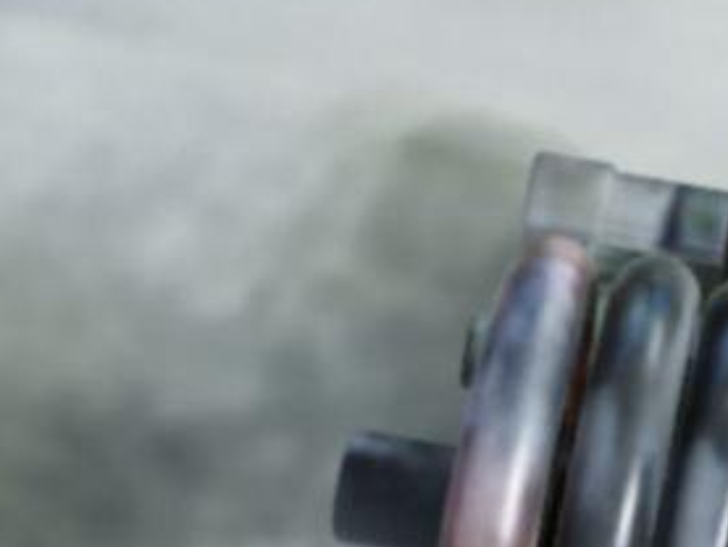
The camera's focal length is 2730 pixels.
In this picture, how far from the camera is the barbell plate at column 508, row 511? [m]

Looks like 0.53 metres.

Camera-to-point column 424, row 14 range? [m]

It's about 1.73 metres away.

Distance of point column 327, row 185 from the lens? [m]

Estimated at 1.70 metres.

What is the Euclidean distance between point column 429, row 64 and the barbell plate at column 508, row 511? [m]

roughly 1.20 metres

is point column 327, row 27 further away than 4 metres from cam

No.

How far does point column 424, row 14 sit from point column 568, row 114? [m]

It comes to 0.11 metres.

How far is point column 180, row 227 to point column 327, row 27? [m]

It's about 0.16 metres.

